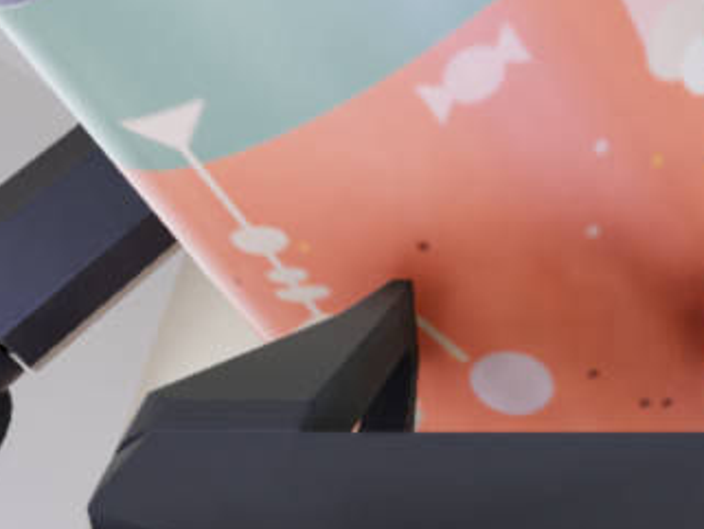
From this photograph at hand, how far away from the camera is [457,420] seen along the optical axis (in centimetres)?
19.9

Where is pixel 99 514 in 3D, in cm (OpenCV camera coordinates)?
(-2.3, 2.3, 10.6)

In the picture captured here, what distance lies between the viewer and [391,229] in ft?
0.57

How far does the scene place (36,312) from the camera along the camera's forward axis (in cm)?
60.0

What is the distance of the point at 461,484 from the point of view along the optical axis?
10.4 cm

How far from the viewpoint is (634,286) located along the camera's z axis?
6.93 inches

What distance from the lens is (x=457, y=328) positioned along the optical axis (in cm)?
18.3

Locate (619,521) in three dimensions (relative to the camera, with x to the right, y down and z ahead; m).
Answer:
(0.024, 0.024, 0.097)

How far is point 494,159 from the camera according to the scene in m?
0.16

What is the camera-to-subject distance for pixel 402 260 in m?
0.18

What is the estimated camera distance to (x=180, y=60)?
163mm

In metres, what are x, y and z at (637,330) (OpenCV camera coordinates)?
(0.049, 0.011, 0.180)

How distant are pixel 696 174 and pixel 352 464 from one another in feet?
0.30
